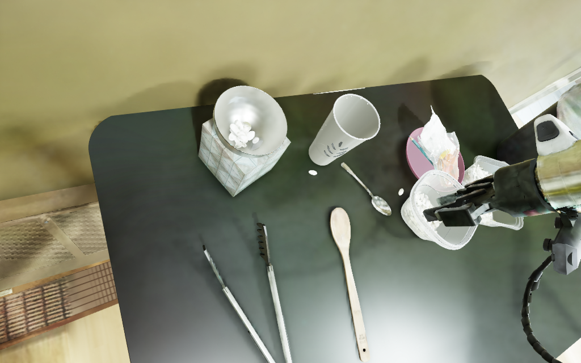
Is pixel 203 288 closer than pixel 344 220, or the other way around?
pixel 203 288

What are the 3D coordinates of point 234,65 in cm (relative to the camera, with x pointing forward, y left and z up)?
(57.1, 10.6, 21.8)

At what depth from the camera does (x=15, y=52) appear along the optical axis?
0.402 m

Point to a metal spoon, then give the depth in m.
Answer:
[386,209], 0.717 m

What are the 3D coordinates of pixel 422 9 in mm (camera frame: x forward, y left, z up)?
(601, -260, 338)

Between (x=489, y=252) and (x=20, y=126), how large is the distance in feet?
3.465

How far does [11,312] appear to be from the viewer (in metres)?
0.999

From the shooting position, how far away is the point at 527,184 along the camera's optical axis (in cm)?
39.1

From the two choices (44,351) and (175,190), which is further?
(44,351)

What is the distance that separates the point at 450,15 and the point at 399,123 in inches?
10.76

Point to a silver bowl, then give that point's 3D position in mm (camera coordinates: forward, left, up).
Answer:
[268,127], at (536, 38, 94)

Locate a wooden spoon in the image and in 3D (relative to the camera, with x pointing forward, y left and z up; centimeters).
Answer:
(344, 237), at (65.4, -11.5, -12.0)

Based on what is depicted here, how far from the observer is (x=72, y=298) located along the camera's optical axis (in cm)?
106.2

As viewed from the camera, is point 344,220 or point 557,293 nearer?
point 344,220

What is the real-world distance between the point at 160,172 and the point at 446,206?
513mm

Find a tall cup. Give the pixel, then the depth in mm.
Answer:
(350, 120), 640 mm

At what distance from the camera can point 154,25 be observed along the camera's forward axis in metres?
0.433

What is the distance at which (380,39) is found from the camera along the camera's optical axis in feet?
2.126

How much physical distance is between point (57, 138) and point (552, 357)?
0.852 metres

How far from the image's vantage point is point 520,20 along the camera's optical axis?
2.534ft

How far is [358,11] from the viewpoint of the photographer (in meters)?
0.544
